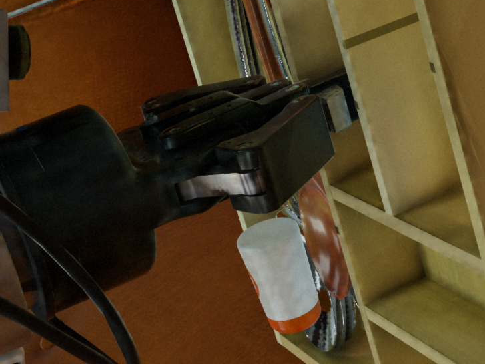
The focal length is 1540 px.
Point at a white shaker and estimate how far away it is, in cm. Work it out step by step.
Location: (295, 308)
Opposite edges: (262, 221), (305, 329)
Size in pixels = √((305 - 262)² + (329 - 221)²) = 116 px
Physical size ≈ 6.1 cm
Distance from the camera = focal length × physical size / size in pixels = 1540 × 6.1 / 116 = 81.0 cm
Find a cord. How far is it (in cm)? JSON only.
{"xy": [37, 5], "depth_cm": 133.2}
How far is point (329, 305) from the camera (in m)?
0.82
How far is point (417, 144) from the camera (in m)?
0.64
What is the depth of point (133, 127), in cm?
66.9
